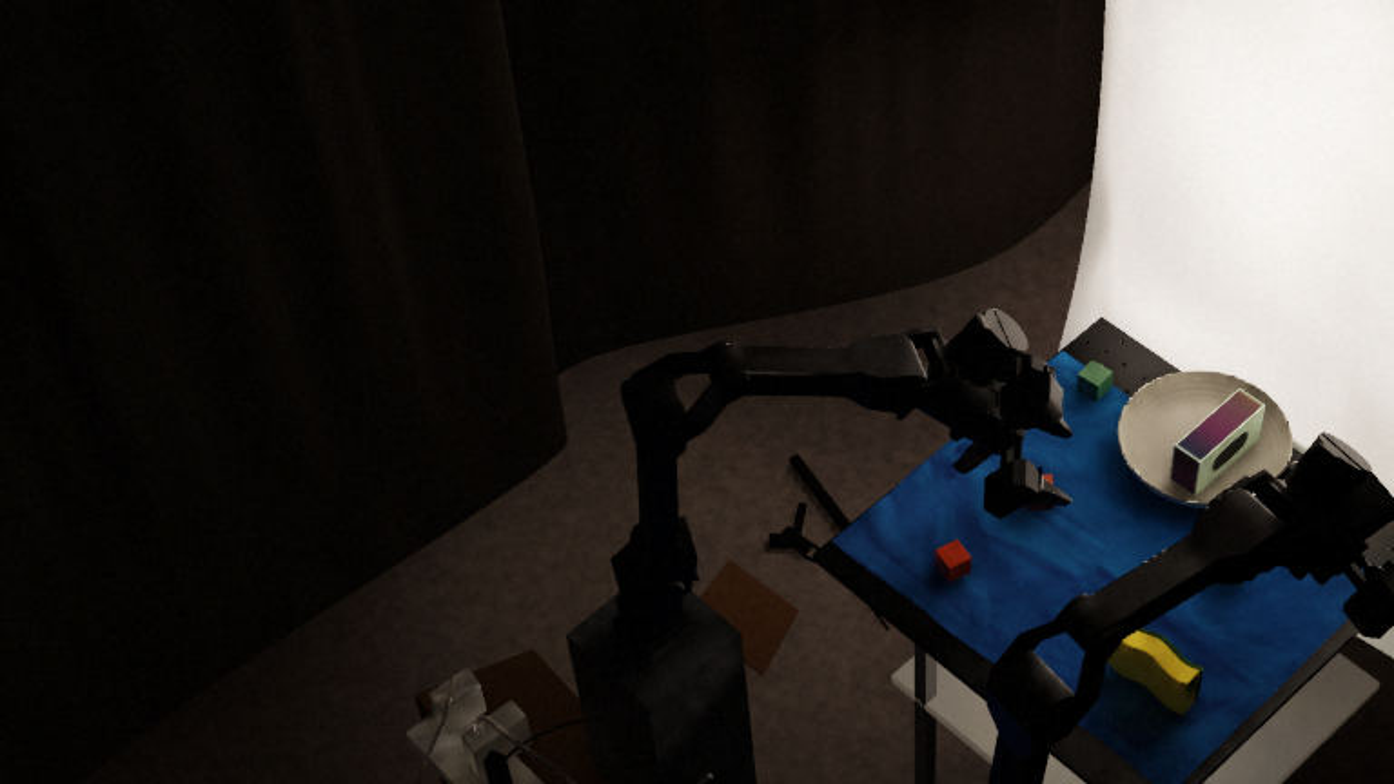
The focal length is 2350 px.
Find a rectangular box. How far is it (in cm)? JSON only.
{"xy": [1235, 436], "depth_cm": 268.4}
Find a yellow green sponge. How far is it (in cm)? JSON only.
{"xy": [1142, 648], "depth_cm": 249.5}
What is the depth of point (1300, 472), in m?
2.159
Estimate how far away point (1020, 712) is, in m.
2.085
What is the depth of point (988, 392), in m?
2.443
